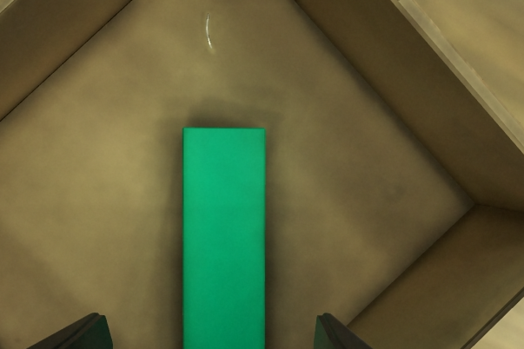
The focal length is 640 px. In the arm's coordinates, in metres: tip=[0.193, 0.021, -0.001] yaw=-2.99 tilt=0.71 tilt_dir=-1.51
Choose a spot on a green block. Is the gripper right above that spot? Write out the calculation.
Green block: pixel (210, 203)
Going straight down, the gripper lands at: (206, 260)
Gap right in the image ≈ 0.001 m
Gap up in the image ≈ 0.020 m
Image right, in the arm's axes = (cos(yaw), sin(yaw)) = (cos(-2.99), sin(-2.99)) = (-0.989, -0.151)
Image up, in the arm's axes = (-sin(yaw), cos(yaw)) = (0.151, -0.989)
Move = gap right × image right + gap up × image up = 0.001 × (-0.989, -0.151) + 0.020 × (0.151, -0.989) = (0.002, -0.020) m
Goal = tip + move = (0.193, 0.021) + (0.002, -0.020) = (0.195, 0.001) m
Length of the move = √(0.002² + (-0.020)²) = 0.02010 m
Lined up (within 0.02 m)? 0.02010 ≥ 0.02, so no
